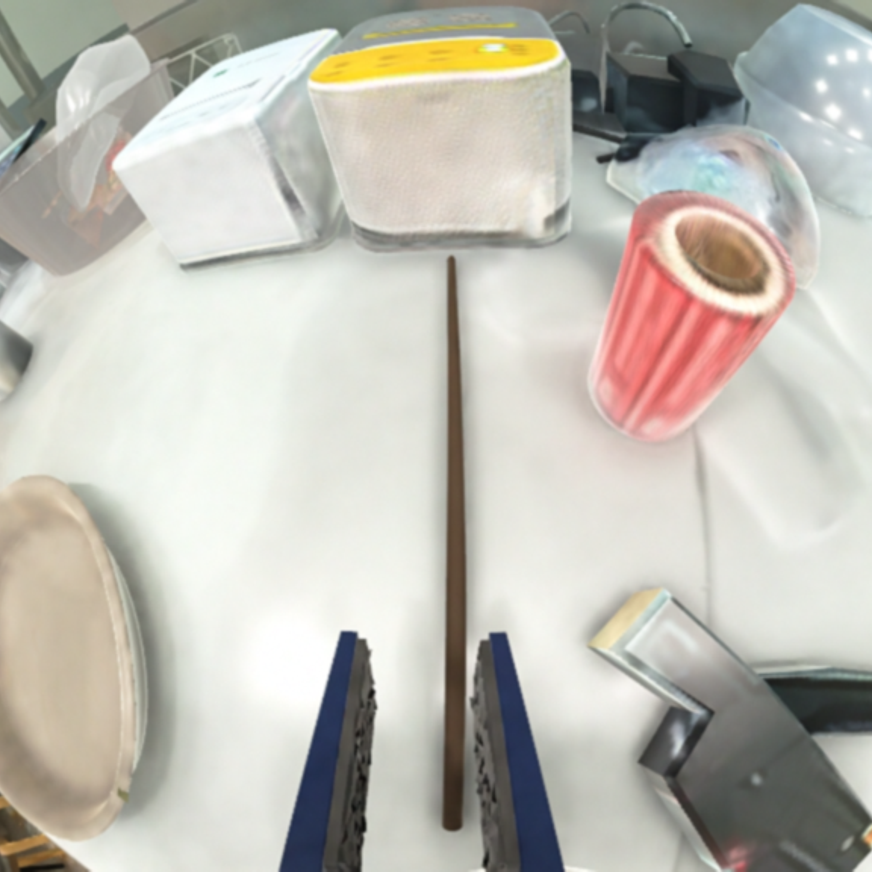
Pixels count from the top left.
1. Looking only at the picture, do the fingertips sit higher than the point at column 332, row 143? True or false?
False
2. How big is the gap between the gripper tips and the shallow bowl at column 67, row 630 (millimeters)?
204 mm
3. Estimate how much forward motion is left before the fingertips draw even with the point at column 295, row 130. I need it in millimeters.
157 mm
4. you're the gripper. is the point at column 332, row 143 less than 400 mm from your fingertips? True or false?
True
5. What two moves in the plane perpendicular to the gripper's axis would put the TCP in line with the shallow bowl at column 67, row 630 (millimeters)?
Left 187 mm, then down 68 mm
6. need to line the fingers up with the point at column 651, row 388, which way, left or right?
Right
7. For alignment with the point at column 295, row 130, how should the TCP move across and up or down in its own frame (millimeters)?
Left 65 mm, then up 162 mm
